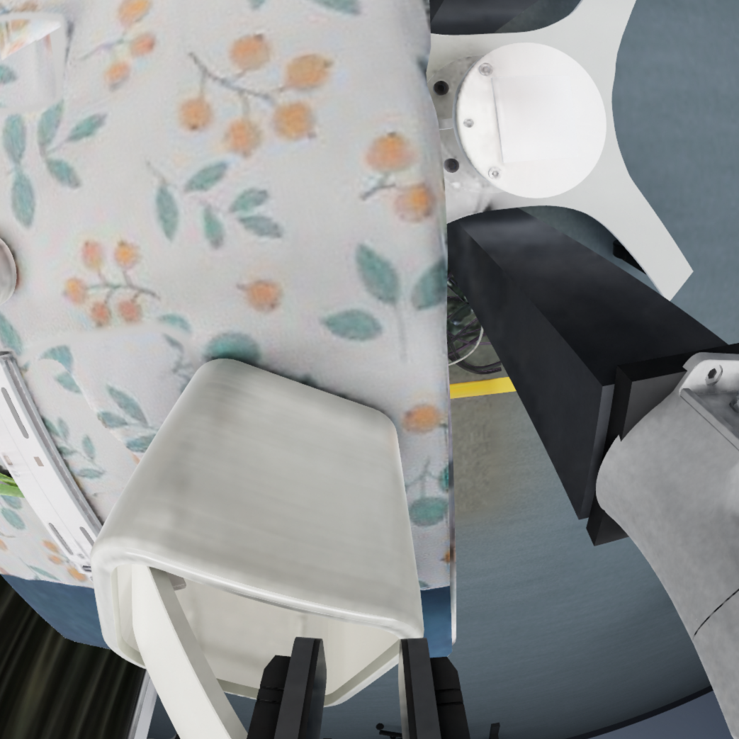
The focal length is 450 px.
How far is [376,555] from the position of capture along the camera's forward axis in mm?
176

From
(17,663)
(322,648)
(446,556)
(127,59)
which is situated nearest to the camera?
(322,648)

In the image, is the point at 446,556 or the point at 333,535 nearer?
the point at 333,535

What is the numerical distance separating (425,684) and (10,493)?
1.417 ft

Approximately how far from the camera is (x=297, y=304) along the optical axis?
0.808ft

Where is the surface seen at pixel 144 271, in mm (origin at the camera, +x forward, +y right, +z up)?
(234, -131, 57)

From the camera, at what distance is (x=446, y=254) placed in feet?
0.762

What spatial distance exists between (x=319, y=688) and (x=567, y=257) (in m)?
0.545

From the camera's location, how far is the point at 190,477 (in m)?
0.171

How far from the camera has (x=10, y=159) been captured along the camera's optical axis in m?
0.192

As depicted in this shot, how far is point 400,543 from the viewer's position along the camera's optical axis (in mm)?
190

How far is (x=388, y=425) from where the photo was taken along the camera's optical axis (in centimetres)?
27.1

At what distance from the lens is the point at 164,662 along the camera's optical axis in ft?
0.478

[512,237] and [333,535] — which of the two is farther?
[512,237]

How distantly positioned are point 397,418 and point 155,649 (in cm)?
19.5

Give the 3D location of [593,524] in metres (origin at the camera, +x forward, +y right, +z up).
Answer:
(0.335, 0.191, -0.134)

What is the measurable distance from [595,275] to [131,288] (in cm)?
45.2
